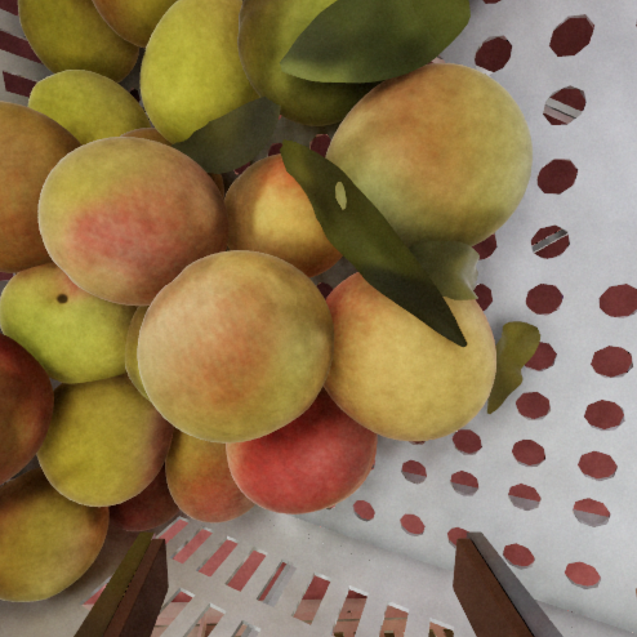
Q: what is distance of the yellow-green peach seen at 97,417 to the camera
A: about 14.2 cm
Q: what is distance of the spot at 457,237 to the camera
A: about 11.3 cm
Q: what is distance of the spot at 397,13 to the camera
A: about 10.6 cm
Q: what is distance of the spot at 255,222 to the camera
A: about 12.6 cm
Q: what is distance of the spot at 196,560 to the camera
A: about 17.4 cm
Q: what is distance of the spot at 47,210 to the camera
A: about 11.0 cm
